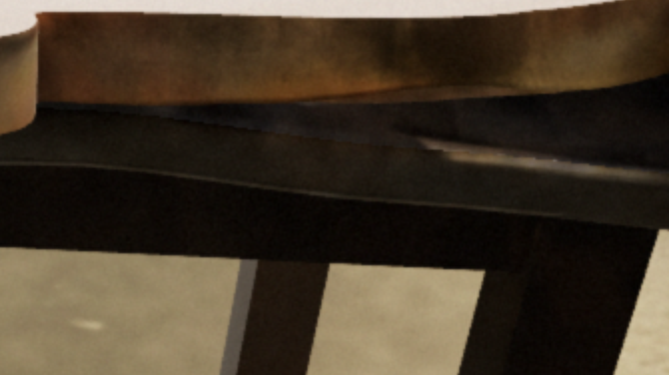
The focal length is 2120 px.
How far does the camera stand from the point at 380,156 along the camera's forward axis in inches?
22.57

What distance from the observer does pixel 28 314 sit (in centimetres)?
125.4

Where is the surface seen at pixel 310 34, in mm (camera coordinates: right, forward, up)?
(-6, 499, 36)

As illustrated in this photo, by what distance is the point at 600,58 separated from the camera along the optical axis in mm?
521

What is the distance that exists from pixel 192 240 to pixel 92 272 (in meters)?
0.67

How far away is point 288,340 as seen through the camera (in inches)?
43.99

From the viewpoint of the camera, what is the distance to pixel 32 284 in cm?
128.0

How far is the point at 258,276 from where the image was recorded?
3.577 ft

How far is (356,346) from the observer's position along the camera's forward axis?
128.0cm

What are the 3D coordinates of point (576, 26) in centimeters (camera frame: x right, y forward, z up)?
(5.8, 51.4, 3.9)

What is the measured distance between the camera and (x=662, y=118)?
61.2 centimetres

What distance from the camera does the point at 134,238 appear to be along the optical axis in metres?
0.64

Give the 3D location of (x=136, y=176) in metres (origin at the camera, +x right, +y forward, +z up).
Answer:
(-0.059, 0.626, 0.003)
